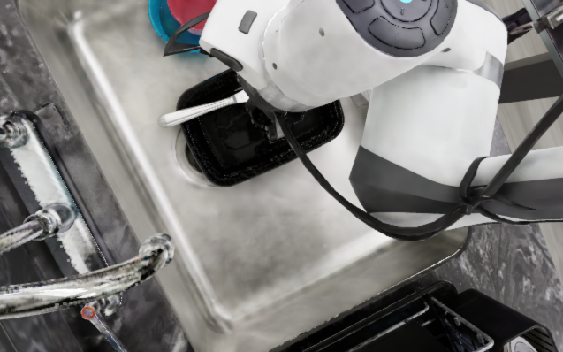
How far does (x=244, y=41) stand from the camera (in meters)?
0.36

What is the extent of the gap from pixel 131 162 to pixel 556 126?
5.016 feet

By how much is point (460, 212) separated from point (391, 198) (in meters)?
0.06

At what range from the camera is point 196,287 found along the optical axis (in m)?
0.65

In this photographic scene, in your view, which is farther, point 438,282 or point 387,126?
point 438,282

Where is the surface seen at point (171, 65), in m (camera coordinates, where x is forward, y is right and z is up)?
(0.637, -0.164, 0.166)

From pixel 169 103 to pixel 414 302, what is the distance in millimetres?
447

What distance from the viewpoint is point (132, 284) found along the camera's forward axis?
246 mm

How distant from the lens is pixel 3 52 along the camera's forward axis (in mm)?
471

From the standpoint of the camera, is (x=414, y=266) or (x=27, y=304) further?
(x=414, y=266)

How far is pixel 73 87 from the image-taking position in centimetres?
55.5

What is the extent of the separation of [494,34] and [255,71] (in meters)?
0.18

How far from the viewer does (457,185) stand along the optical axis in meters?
0.27

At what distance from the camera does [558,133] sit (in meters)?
1.54

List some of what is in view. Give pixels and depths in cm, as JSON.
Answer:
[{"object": "knife", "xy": [178, 118], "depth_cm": 59.0}, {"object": "faucet handle", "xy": [94, 313], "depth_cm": 44.2}, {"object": "faucet spout", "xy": [154, 258], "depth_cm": 26.8}]

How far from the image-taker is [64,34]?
597 millimetres

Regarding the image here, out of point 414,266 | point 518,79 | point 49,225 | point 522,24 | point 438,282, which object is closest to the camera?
point 49,225

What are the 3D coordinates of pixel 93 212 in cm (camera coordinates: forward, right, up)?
(49.8, -22.0, -4.3)
